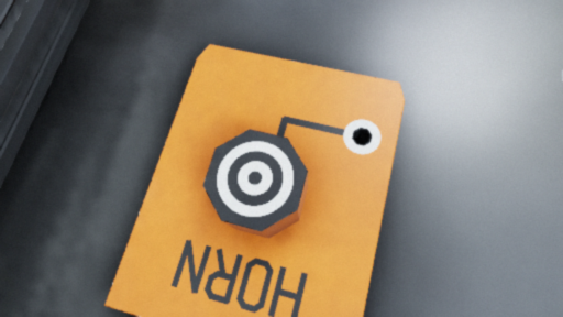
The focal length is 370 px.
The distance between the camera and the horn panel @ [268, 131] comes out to 13.2cm.
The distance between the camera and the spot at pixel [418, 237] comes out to 12.6cm.
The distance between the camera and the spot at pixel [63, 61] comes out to 15.7cm.
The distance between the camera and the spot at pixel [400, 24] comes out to 15.1cm.
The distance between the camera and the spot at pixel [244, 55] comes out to 14.2cm.
